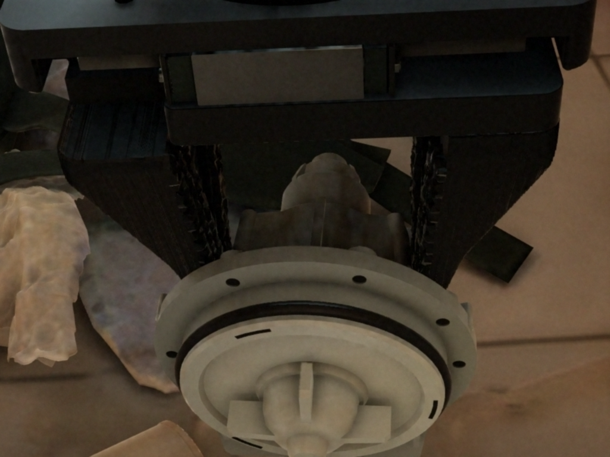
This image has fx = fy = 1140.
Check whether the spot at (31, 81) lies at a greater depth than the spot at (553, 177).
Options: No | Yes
No

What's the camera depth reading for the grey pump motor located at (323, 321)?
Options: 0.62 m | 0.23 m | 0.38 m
0.23 m

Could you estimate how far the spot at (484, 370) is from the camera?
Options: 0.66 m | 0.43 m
0.43 m

